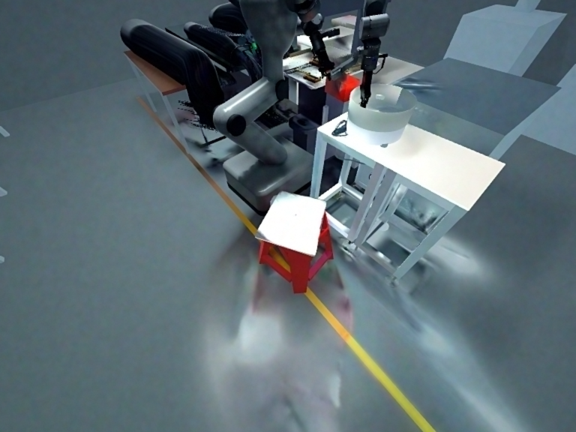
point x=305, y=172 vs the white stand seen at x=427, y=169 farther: point x=305, y=172
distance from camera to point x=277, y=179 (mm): 1493
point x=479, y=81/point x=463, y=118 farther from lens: point x=479, y=81
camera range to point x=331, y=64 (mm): 1135
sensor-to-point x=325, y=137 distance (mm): 1084
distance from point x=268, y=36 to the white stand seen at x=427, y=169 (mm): 923
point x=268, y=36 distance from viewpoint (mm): 1028
